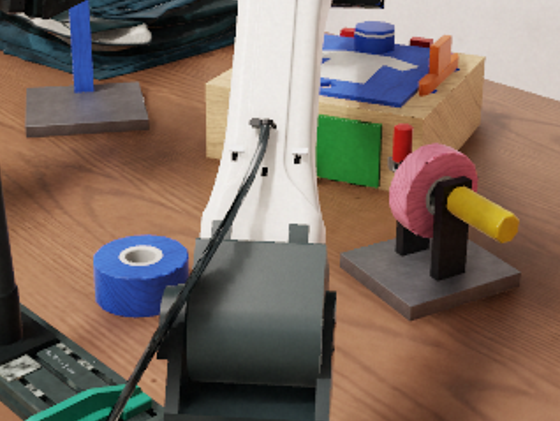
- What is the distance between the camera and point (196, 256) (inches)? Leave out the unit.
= 21.3
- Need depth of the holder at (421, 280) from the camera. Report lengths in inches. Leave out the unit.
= 33.2
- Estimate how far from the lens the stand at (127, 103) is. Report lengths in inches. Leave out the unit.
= 47.8
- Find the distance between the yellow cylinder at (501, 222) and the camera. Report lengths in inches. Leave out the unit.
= 30.2
